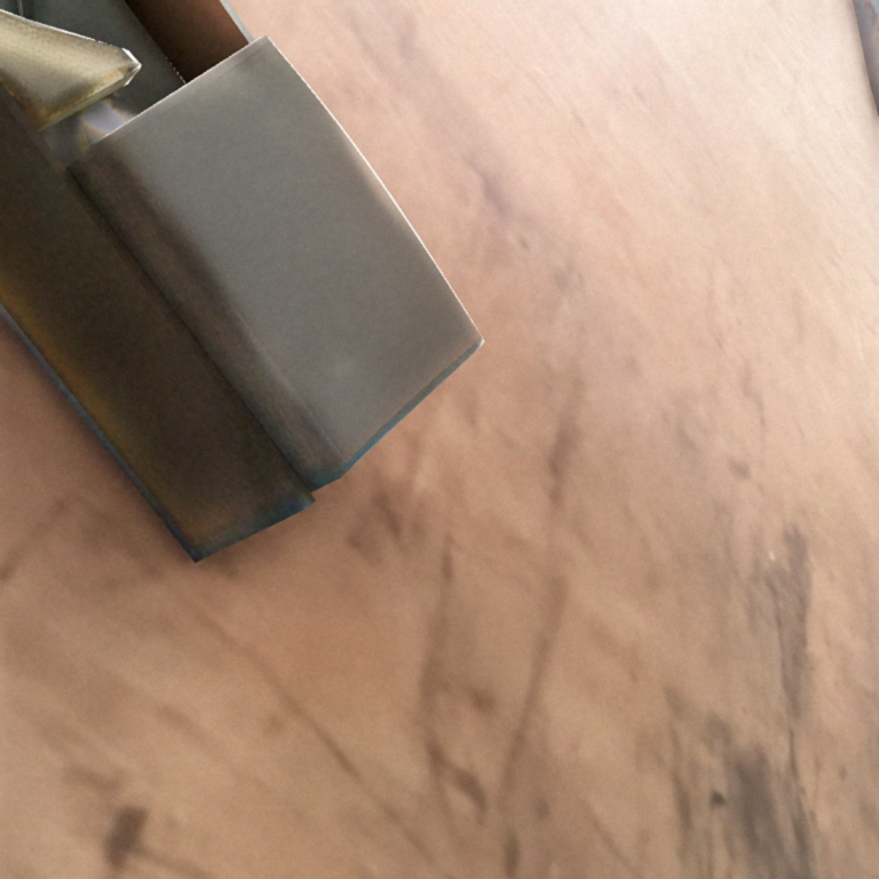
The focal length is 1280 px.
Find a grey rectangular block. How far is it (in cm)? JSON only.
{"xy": [299, 222], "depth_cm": 20.7}
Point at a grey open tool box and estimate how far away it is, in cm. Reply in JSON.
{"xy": [93, 294], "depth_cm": 19.5}
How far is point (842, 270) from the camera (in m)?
0.481
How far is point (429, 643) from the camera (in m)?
0.252
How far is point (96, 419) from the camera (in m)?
0.209
